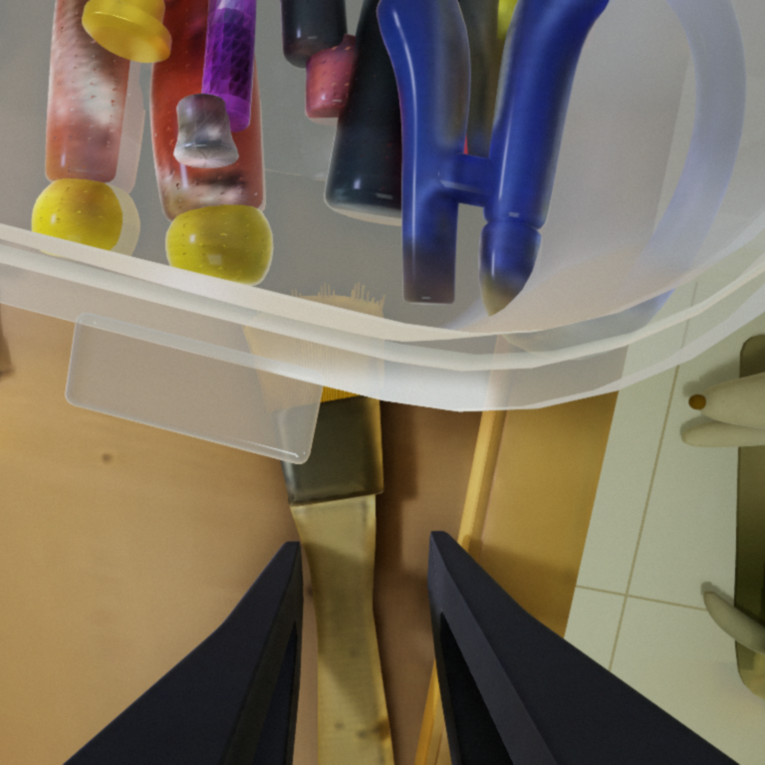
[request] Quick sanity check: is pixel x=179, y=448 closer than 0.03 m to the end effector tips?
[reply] no
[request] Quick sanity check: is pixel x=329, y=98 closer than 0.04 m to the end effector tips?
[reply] no
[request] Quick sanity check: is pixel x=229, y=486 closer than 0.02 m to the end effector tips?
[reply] no
